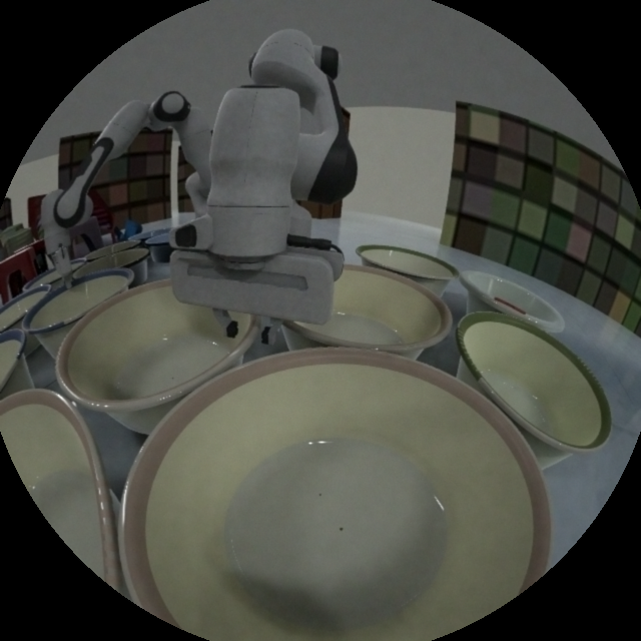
Operator: Please give distance of the spot at (408, 494) from the white basin at (495, 293). Use a full sentence.
Robot: The distance of the spot at (408, 494) from the white basin at (495, 293) is about 73.5 centimetres.
Operator: Is the spot at (267, 149) or is the white basin at (495, 293) the farther one from the camera? Use a full sentence.
Robot: When the spot at (267, 149) and the white basin at (495, 293) are compared by camera distance, the farther is the white basin at (495, 293).
Operator: Of the spot at (315, 249) and the spot at (149, 314), which is a longer way from the camera? Use a full sentence.
Robot: Checking the spot at (315, 249) against the spot at (149, 314), the farther from the camera turns out to be the spot at (149, 314).
